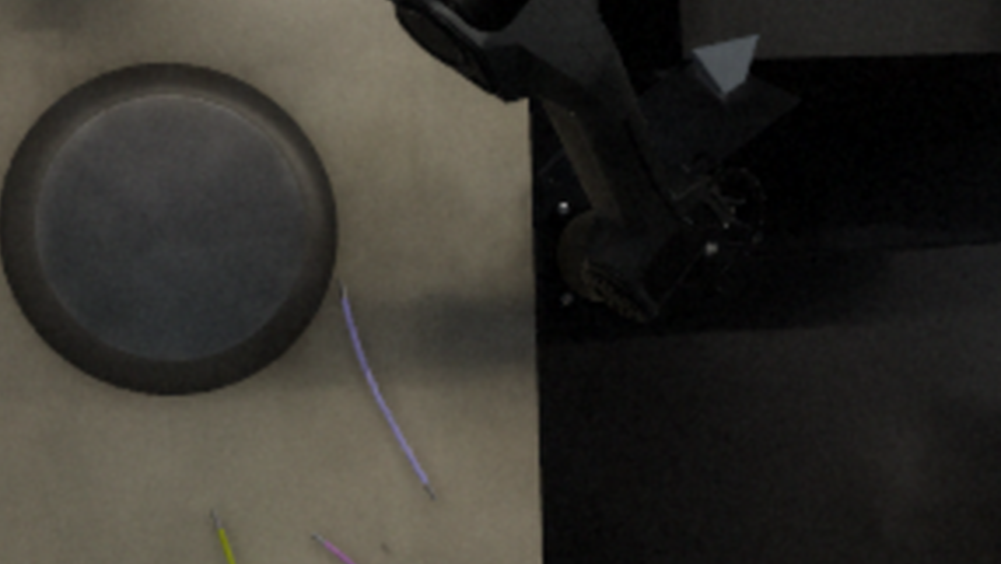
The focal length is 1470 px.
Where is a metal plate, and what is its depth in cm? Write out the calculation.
Pixel: (232, 201)
Edges: (47, 108), (288, 349)
Size in the image = sqrt((288 - 47)^2 + (349 - 108)^2) = 341 px
Physical size ≈ 25.1 cm
Depth = focal length * physical size / size in the image = 1470 * 25.1 / 341 = 108.2 cm
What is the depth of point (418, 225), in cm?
117.0
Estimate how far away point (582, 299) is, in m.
1.166
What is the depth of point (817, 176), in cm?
177.2
